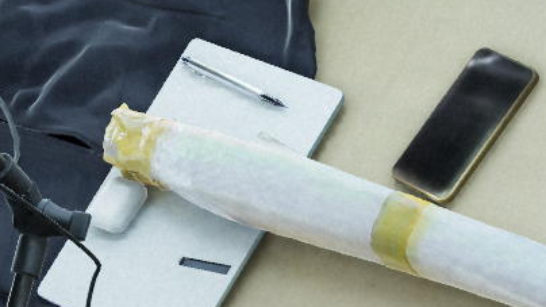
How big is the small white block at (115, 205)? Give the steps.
Real size: about 5.5 cm
Endpoints: (100, 228), (133, 181)
Apparent size = sqrt((133 - 100)^2 + (228 - 181)^2) = 57 px
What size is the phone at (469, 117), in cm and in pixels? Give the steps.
Real size: about 15.0 cm
Endpoints: (416, 191), (512, 59)
Apparent size = sqrt((512 - 416)^2 + (191 - 59)^2) = 163 px
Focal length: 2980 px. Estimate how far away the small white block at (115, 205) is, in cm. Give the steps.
Distance = focal length * real size / apparent size = 2980 * 5.5 / 57 = 287.5 cm
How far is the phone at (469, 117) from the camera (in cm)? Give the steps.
Distance = focal length * real size / apparent size = 2980 * 15.0 / 163 = 274.2 cm
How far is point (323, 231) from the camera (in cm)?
267.6
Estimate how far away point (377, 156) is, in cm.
276.5
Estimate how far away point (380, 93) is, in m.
2.798
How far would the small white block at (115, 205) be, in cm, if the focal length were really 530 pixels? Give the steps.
Distance = focal length * real size / apparent size = 530 * 5.5 / 57 = 51.1 cm
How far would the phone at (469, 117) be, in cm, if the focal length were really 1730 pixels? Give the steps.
Distance = focal length * real size / apparent size = 1730 * 15.0 / 163 = 159.2 cm
